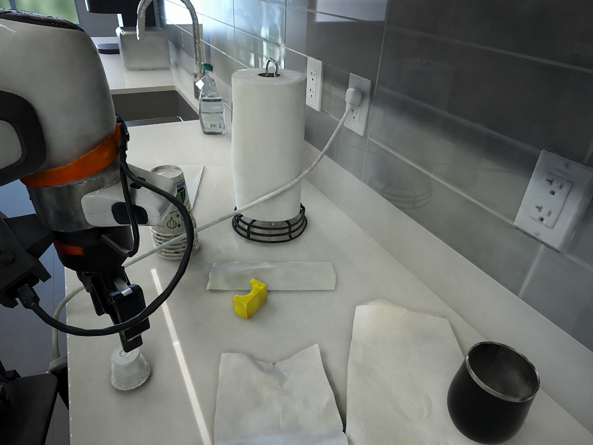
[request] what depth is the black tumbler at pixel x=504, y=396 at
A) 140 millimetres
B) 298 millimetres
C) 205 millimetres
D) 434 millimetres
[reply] D
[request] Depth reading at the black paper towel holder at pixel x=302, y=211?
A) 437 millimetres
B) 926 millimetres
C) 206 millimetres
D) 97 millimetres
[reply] B
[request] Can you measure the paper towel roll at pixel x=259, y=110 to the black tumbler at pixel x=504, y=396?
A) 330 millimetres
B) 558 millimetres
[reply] B
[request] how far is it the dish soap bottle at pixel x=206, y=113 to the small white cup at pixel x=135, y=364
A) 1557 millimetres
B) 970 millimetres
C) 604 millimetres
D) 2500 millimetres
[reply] B
